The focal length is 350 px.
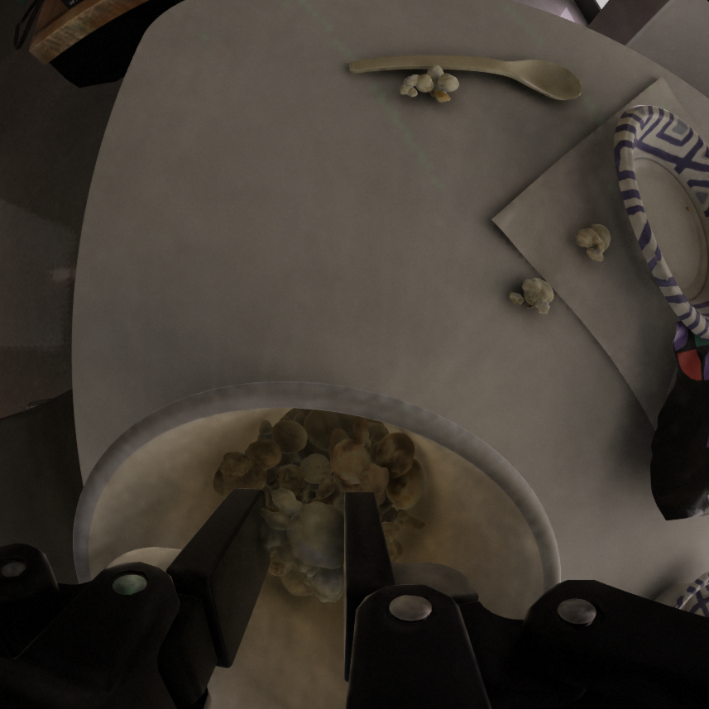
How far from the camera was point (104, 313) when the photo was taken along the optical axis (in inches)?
6.05

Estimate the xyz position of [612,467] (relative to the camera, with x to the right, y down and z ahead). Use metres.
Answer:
(0.152, 0.065, 0.161)

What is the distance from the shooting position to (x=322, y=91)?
0.16 meters

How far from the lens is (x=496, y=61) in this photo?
147mm

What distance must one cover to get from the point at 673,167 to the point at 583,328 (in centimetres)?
16.0

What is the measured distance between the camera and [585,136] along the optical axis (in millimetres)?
159

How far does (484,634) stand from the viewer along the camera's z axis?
31 millimetres

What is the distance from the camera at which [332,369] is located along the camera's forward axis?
157mm

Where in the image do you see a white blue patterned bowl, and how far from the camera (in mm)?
(685, 195), 158 mm

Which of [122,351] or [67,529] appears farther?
[67,529]

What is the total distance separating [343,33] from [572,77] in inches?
5.85

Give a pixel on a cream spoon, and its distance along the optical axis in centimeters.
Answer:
(556, 74), 15.3 centimeters

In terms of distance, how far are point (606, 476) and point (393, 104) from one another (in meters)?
0.24

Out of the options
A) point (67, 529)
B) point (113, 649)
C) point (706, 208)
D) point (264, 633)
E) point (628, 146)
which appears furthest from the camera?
point (67, 529)

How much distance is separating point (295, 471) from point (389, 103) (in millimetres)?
182

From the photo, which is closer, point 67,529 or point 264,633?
point 264,633

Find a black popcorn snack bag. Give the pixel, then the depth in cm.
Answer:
(704,409), 11.6 cm

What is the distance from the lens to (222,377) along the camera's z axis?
155 millimetres

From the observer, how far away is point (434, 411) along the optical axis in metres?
0.16

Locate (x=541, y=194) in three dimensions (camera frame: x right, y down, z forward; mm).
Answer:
(99, -84, 155)
